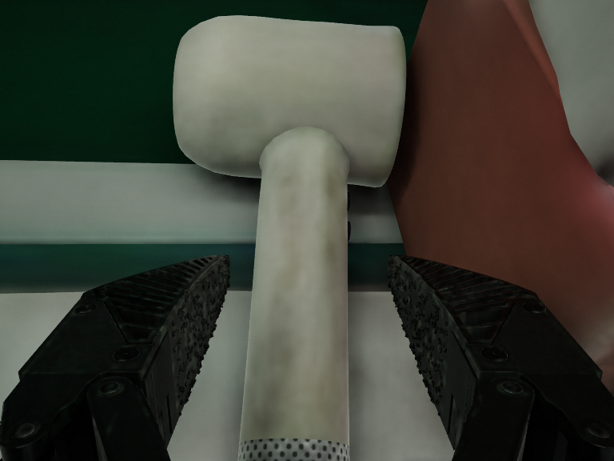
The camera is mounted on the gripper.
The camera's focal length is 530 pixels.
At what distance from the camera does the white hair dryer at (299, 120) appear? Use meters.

The white hair dryer at (299, 120) lies at roughly 0.233 m from the camera.

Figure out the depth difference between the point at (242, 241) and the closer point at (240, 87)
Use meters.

Compared with the point at (240, 87), the point at (242, 241) is farther from the lens by 0.035 m.

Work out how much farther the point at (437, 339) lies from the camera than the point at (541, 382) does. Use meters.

The extra depth of the point at (437, 339) over the point at (541, 382) is 0.034 m.

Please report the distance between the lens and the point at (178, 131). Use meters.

The range from the camera to the point at (178, 131) is 0.245 m.

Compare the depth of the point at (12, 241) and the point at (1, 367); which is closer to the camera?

Looking at the point at (12, 241) and the point at (1, 367), the camera sits closer to the point at (1, 367).

